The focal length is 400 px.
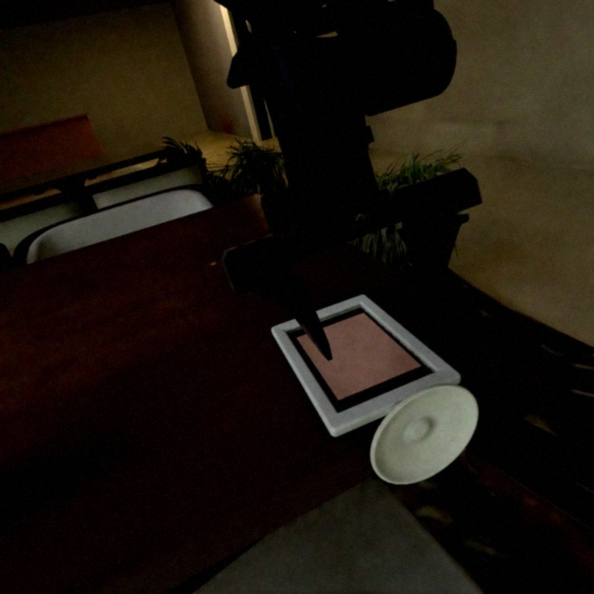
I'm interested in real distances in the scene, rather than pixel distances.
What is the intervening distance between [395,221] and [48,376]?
16.82 inches

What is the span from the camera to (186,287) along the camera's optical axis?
0.61 meters

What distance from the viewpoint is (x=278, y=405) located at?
0.35m

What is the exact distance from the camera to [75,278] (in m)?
0.74

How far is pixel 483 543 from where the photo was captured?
73.0cm

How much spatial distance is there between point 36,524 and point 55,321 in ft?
1.20

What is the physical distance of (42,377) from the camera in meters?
0.47

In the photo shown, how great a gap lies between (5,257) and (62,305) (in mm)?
699

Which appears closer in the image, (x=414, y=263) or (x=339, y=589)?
(x=414, y=263)

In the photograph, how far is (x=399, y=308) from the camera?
0.45 metres

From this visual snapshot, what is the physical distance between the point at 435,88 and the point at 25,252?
3.970ft

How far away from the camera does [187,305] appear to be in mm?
555

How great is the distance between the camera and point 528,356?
0.35 m

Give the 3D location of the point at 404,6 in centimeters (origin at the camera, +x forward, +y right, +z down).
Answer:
(26.5, 7.1, -19.2)

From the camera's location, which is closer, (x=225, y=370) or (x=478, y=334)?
(x=478, y=334)

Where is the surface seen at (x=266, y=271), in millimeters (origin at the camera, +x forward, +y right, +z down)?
(250, -19, -16)

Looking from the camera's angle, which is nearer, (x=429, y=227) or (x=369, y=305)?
(x=429, y=227)
